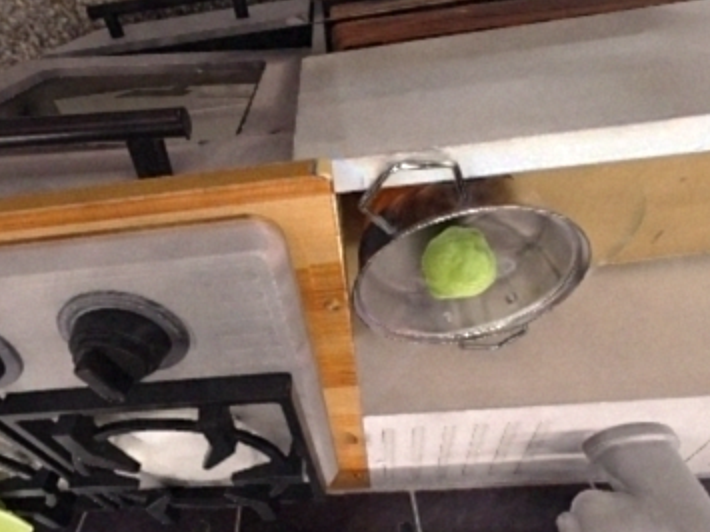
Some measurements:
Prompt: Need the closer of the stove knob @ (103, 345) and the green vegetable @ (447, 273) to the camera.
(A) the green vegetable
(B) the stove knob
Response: B

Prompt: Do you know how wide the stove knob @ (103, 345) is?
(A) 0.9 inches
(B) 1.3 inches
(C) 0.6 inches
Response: B

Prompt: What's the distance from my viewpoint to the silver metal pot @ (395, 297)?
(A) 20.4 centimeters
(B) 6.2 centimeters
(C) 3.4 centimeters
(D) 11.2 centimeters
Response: A

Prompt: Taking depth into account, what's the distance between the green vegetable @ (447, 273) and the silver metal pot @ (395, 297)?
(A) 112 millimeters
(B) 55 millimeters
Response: B

